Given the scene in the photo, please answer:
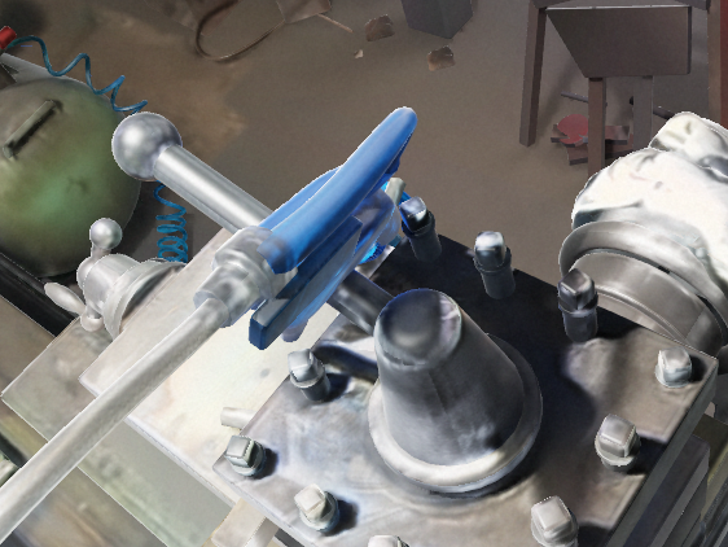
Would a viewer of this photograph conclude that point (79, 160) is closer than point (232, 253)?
No

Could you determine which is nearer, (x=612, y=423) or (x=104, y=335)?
(x=612, y=423)

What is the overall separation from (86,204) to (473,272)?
1.401 m

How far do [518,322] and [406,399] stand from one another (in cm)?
8.0

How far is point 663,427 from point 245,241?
16.9 cm

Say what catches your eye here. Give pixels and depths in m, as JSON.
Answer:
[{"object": "slide crank", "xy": [114, 289], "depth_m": 0.536}, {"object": "air blow gun", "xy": [294, 245], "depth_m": 0.215}, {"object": "conical metal hub", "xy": [444, 419], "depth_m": 0.280}, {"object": "blue coiled air hose", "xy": [58, 74], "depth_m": 1.615}]

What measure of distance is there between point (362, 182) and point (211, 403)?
270 mm

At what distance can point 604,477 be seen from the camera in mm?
293

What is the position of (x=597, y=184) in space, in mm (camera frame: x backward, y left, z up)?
(-595, -162, 61)

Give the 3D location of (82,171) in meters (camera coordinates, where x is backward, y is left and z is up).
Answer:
(-1.607, 0.518, 0.187)

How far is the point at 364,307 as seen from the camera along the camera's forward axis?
28.2 centimetres

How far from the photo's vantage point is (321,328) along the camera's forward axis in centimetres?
48.1

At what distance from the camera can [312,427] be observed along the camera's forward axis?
0.336 m

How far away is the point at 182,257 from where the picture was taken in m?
1.840

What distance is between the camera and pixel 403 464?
304mm

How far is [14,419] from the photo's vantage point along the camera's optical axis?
713 millimetres

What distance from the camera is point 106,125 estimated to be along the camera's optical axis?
1.653 m

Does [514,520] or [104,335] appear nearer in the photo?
[514,520]
